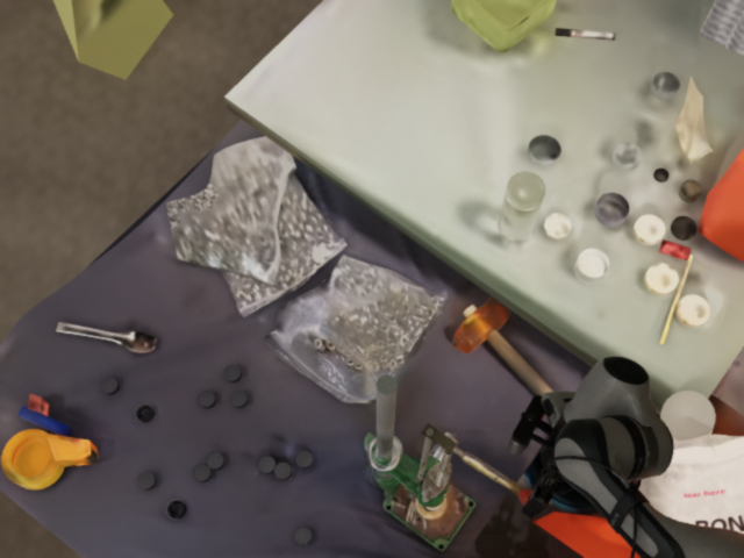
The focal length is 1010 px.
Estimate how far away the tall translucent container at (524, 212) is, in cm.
182.9
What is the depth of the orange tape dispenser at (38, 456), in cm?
182.3
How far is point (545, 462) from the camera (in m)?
1.63
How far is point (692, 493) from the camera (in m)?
1.76
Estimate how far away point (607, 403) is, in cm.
149.6
